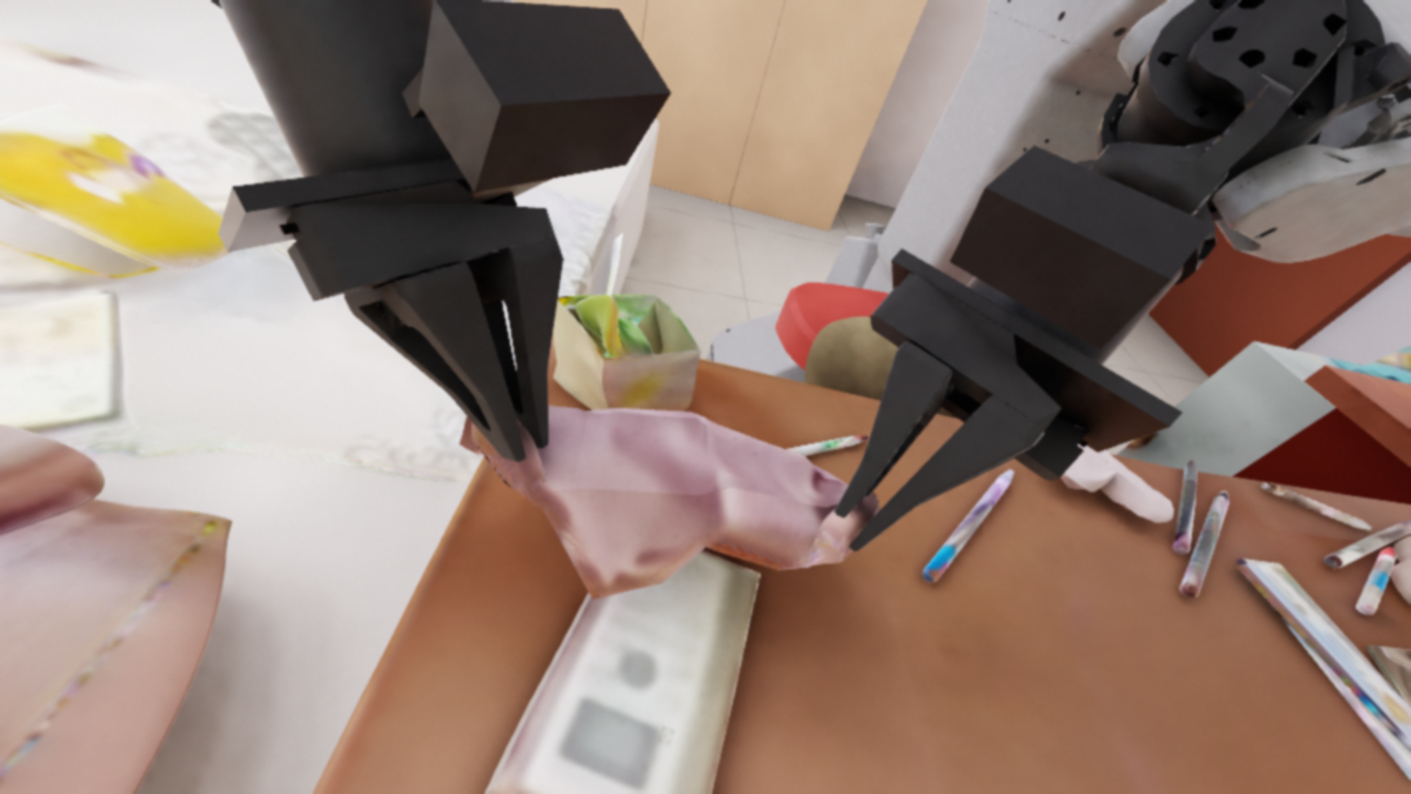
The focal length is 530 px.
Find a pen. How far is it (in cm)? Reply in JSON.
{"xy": [1193, 576], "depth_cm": 36.5}
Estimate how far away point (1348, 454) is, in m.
0.689
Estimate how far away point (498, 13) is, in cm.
9.8
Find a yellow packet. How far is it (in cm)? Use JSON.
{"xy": [48, 175], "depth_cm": 70.3}
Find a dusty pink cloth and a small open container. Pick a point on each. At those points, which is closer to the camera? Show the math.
Dusty pink cloth: at (605, 469), depth: about 21.8 cm
Small open container: at (591, 353), depth: about 31.3 cm
Depths: 21.8 < 31.3
Closer to the camera: dusty pink cloth
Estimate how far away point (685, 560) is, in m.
0.218
